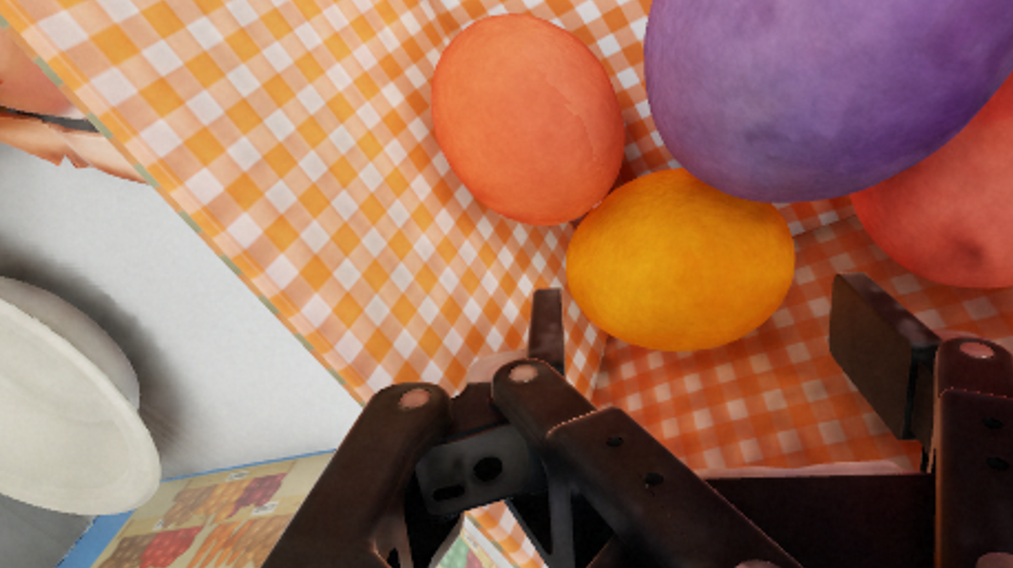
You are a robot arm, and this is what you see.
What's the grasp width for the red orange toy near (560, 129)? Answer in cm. About 4.3 centimeters across.
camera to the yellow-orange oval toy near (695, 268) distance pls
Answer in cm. It's roughly 15.8 centimeters from the lens.
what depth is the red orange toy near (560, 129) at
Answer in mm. Close to 149 millimeters.
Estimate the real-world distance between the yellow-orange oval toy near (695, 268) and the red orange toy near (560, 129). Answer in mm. Somewhere around 45 millimeters.
